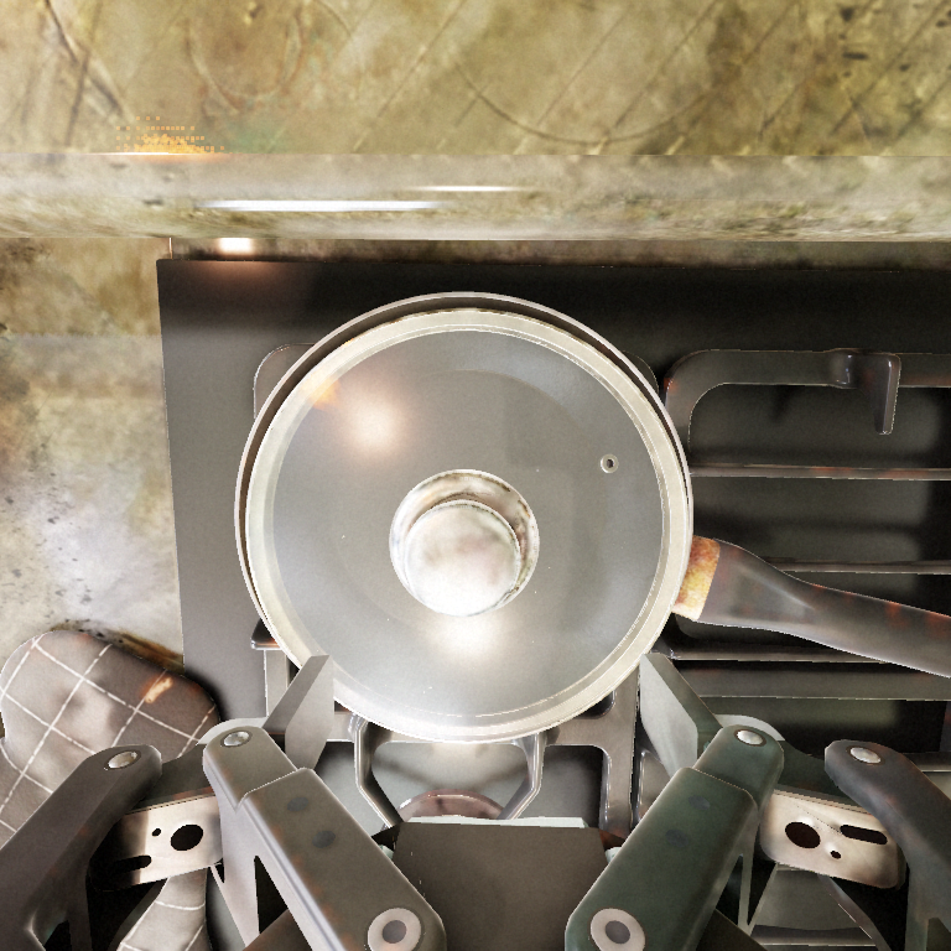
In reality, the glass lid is 0.19 m wide.
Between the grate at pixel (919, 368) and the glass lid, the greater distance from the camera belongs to the grate.
